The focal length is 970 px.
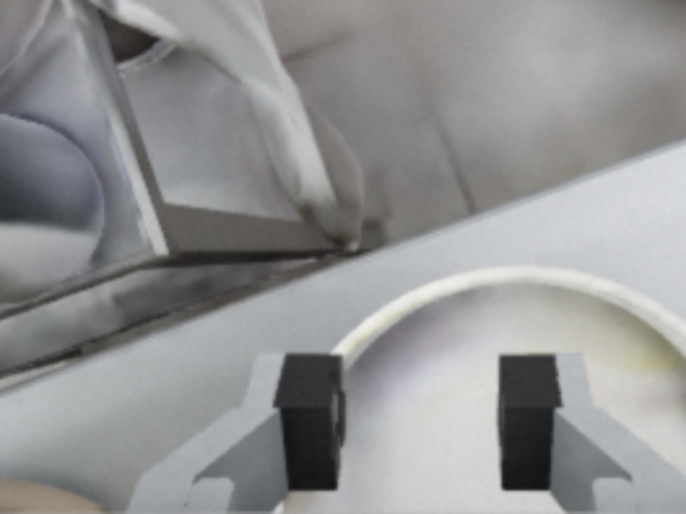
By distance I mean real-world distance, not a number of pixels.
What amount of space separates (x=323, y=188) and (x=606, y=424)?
28.03 inches

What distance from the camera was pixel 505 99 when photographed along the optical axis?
115.1cm

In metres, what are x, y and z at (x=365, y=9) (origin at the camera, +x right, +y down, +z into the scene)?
(0.027, -0.302, 1.175)

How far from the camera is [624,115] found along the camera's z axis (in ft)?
3.706

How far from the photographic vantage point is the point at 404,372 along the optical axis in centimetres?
25.9

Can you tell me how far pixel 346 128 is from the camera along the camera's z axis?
1179 millimetres

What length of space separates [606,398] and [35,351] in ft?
2.570

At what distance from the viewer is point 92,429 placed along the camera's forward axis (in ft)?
1.116

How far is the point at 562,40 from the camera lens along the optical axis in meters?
1.140

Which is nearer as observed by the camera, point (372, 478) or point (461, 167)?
point (372, 478)

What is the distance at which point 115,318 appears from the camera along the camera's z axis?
36.89 inches

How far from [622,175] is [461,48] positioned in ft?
2.875

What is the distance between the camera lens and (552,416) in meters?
0.154

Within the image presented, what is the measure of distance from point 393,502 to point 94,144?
0.753 feet

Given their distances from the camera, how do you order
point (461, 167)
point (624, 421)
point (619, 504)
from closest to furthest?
1. point (619, 504)
2. point (624, 421)
3. point (461, 167)

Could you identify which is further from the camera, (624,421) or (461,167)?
(461,167)

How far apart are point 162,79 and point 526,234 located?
67.2 cm

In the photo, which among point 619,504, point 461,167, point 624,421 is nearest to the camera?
point 619,504

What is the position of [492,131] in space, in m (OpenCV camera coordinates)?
(0.179, -0.151, 1.153)

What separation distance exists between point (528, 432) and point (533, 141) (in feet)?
3.357

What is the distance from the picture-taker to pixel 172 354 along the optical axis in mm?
336

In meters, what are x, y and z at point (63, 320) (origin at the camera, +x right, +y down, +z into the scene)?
(-0.257, 0.058, 0.944)

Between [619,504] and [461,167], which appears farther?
[461,167]
